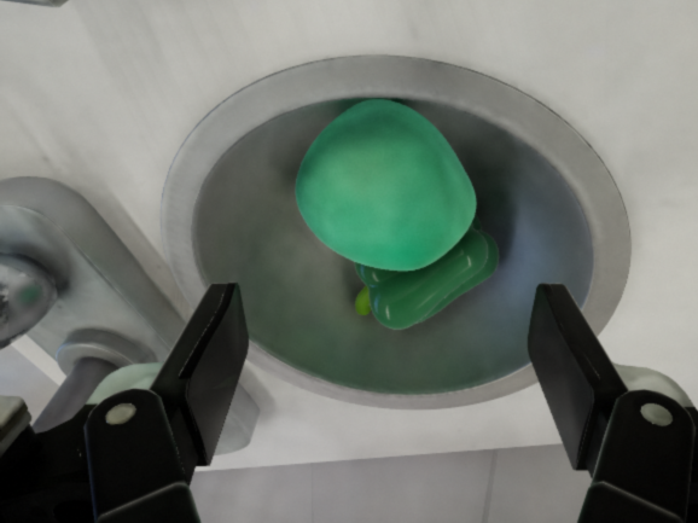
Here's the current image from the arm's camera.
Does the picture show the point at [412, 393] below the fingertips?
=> Yes.
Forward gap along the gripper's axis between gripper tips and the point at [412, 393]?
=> Approx. 5.5 cm.
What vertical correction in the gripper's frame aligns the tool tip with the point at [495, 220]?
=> Down 2.5 cm.
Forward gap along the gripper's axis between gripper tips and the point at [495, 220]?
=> Approx. 9.4 cm.
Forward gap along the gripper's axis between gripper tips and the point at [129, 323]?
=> Approx. 4.2 cm.
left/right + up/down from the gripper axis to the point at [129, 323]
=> Left 9.9 cm / down 4.4 cm.
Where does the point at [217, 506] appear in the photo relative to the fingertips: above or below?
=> Below.
